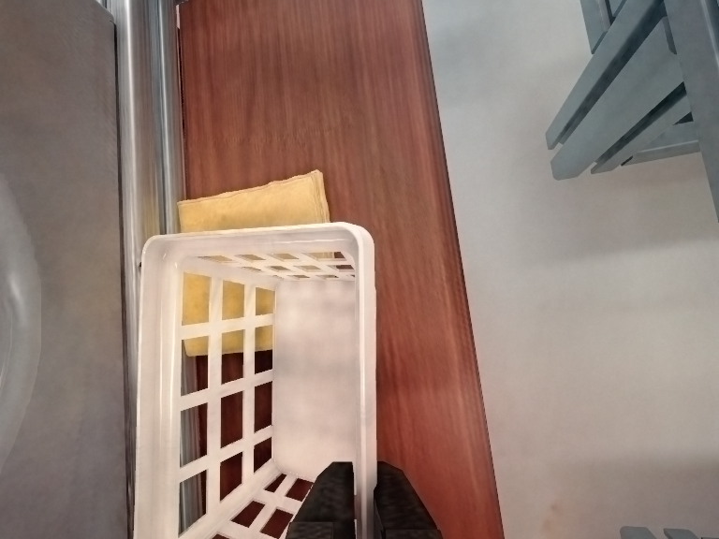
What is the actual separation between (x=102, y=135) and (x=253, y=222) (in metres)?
0.09

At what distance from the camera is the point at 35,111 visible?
14.9 centimetres

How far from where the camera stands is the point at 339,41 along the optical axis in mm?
200

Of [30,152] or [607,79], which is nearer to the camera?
[30,152]

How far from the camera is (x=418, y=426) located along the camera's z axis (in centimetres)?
16.9

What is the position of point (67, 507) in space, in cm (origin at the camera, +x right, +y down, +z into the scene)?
(-12.8, 10.4, 14.0)

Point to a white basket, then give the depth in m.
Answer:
(323, 424), 0.169 m

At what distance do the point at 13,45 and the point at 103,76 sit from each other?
42 millimetres

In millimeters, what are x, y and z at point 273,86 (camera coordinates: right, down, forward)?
(-56, -120, 210)

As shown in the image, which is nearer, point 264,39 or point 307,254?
point 307,254

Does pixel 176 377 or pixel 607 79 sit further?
pixel 607 79

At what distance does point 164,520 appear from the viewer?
13.8cm

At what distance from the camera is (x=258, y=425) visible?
19.2cm

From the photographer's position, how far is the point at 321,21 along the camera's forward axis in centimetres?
20.5

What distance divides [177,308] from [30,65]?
135 millimetres

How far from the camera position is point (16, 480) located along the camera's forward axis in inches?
4.93

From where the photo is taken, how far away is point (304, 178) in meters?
0.19

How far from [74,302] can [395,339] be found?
0.16 metres
